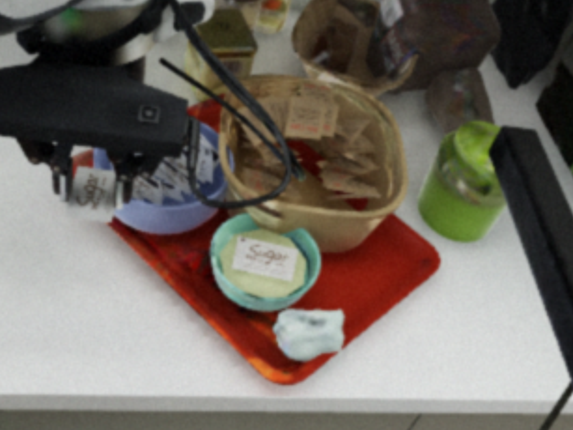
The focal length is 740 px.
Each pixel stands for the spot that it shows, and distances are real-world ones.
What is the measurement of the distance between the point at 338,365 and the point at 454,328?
14.4 cm

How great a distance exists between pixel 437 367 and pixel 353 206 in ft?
0.702

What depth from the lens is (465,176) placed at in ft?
2.664

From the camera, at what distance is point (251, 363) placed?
0.699m

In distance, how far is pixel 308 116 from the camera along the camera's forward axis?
82.0 cm

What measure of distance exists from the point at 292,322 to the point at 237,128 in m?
0.272

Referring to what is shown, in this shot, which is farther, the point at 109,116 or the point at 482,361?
the point at 482,361

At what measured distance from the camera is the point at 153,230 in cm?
75.5

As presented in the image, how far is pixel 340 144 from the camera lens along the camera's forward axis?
2.757 feet

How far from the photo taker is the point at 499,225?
36.11 inches

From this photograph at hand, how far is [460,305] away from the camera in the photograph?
820 millimetres

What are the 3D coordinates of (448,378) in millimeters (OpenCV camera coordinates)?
(165, 165, 755)

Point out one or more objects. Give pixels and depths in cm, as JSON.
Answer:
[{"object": "green bowl", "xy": [256, 290], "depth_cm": 72.3}]

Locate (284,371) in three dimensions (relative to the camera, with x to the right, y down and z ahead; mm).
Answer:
(-1, 145, 707)

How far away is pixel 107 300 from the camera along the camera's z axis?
0.736 meters

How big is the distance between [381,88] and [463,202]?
187mm

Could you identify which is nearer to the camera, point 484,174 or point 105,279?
point 105,279
